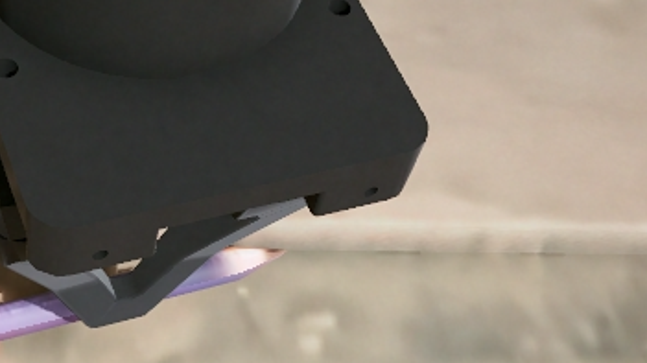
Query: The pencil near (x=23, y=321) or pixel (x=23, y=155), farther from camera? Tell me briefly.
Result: The pencil near (x=23, y=321) is the farther one.
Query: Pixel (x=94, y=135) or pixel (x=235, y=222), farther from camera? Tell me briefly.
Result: Pixel (x=235, y=222) is the farther one.
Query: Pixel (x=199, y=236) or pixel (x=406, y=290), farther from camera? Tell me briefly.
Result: Pixel (x=406, y=290) is the farther one.
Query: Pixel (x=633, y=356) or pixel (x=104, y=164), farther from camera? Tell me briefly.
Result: Pixel (x=633, y=356) is the farther one.
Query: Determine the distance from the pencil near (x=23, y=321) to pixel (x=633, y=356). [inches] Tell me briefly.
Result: Best guess: 5.9 in.
